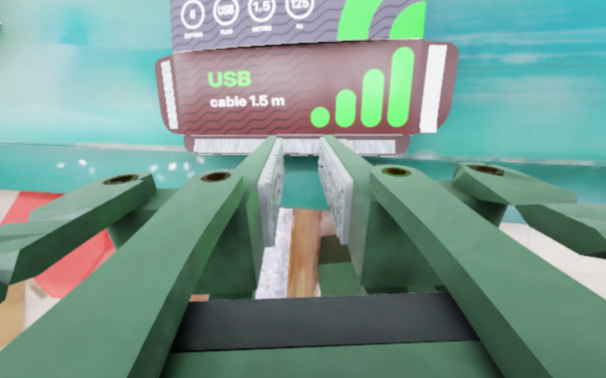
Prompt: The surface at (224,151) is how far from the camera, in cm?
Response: 14.9 centimeters

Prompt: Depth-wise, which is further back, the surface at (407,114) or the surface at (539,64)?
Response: The surface at (539,64)

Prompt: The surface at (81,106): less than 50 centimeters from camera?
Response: Yep

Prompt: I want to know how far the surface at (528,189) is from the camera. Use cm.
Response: 3.8 centimeters

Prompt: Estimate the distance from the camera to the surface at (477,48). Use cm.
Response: 16.6 centimeters

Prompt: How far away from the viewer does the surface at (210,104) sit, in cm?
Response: 14.5 centimeters

